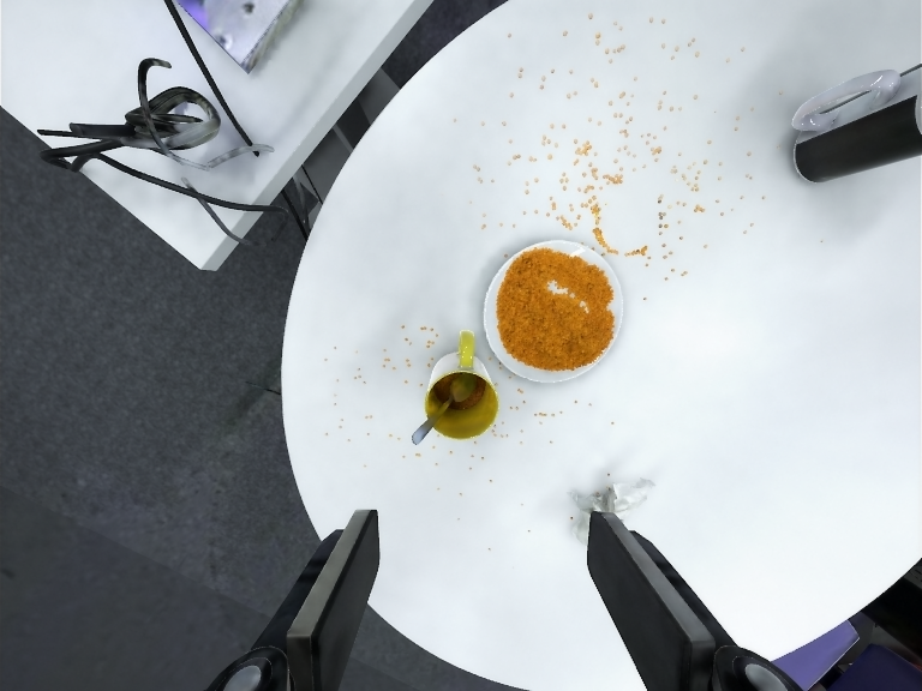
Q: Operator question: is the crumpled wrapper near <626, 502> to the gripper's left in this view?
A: no
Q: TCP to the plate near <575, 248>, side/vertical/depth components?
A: 14.1 centimetres to the right, 15.7 centimetres up and 27.4 centimetres forward in the hand's frame.
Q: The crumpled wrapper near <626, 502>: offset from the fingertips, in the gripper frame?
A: In the tool frame, the offset from the fingertips to the crumpled wrapper near <626, 502> is 24.9 centimetres to the right, 21.6 centimetres down and 30.6 centimetres forward.
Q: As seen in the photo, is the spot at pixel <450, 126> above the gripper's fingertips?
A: Yes.
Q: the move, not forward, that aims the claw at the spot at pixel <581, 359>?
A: That's 16.1 centimetres to the right and 1.1 centimetres up.
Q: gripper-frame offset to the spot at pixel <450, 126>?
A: Measured from the fingertips in the end effector's frame, the spot at pixel <450, 126> lies 1.9 centimetres to the left, 30.1 centimetres up and 27.0 centimetres forward.
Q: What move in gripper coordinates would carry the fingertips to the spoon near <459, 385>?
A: The fingertips will meet the spoon near <459, 385> after a gripper-frame move of 0.9 centimetres to the left, 2.2 centimetres down and 27.2 centimetres forward.
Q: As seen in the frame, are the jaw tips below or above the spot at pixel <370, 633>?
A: In the frame, the jaw tips are above the spot at pixel <370, 633>.
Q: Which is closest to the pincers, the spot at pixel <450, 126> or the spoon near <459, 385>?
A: It's the spoon near <459, 385>.
